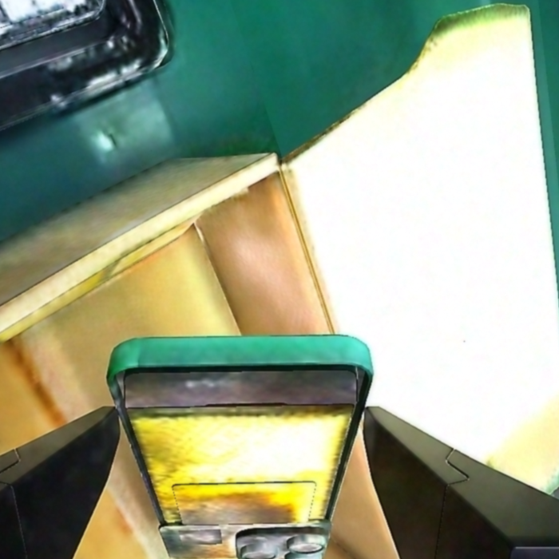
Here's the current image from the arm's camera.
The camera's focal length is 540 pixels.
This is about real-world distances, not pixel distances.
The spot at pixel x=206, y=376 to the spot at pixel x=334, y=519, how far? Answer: Approx. 8.2 inches
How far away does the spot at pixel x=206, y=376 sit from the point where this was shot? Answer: Approx. 5.3 inches
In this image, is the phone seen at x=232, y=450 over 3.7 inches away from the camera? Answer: Yep
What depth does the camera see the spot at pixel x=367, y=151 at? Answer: Approx. 8.0 inches
